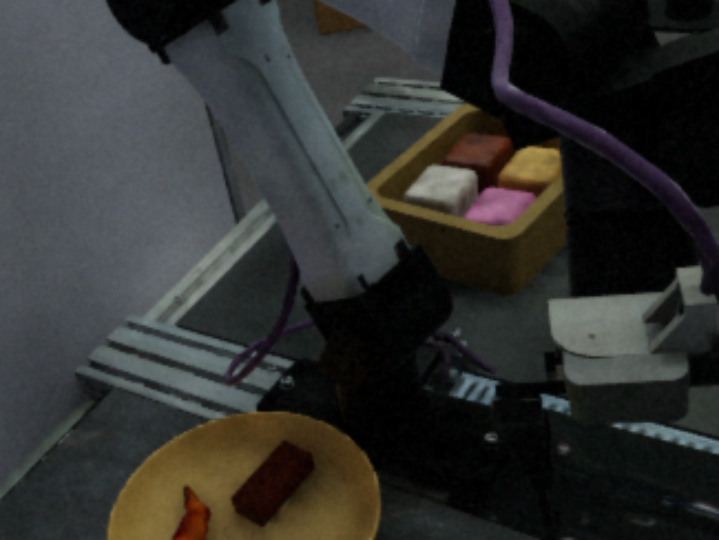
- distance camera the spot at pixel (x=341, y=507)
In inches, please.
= 26.4
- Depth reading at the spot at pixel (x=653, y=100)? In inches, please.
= 16.4
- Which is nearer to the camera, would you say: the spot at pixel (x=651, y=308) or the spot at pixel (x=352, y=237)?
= spot at pixel (x=651, y=308)
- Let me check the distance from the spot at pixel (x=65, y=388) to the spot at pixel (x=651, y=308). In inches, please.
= 24.4
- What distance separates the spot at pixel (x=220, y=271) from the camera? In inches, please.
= 37.3
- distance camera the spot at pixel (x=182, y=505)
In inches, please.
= 27.3
